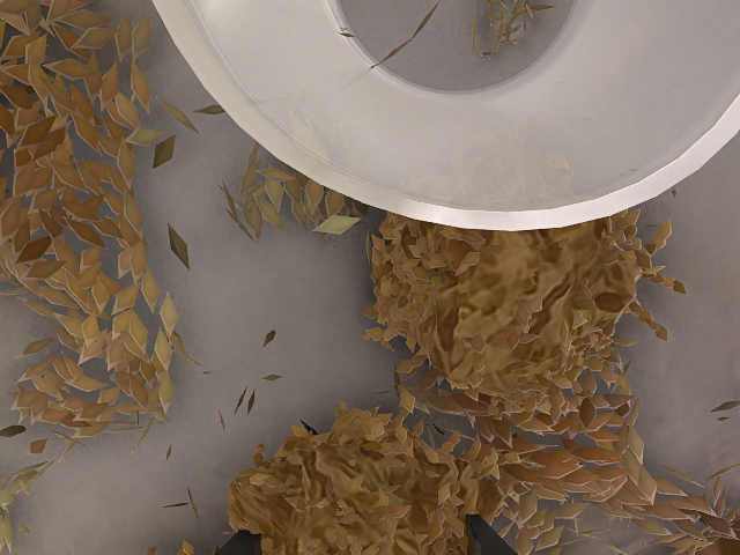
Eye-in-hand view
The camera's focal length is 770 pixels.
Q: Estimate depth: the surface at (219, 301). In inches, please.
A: 6 in
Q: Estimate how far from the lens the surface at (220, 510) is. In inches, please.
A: 7 in
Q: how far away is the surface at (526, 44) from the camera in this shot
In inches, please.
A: 6 in
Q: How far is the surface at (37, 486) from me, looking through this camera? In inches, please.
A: 7 in
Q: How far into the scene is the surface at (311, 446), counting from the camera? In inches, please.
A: 5 in
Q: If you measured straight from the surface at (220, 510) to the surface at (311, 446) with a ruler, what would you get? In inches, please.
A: 2 in
